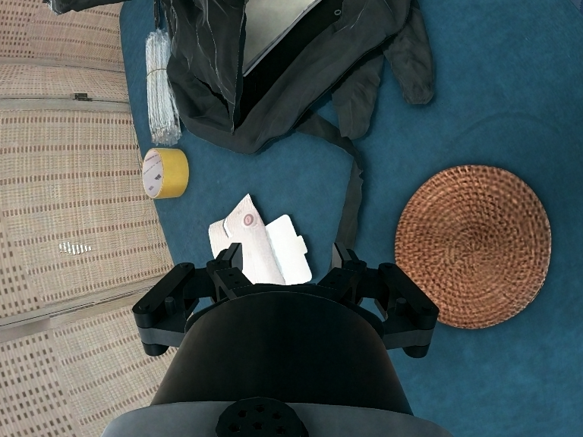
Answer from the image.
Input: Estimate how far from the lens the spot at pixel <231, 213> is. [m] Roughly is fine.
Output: 0.38
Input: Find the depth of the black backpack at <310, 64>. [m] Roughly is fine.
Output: 0.28
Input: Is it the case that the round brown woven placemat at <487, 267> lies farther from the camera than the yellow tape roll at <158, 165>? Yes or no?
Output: No
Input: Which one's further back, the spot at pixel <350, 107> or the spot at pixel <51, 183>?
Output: spot at pixel <51, 183>
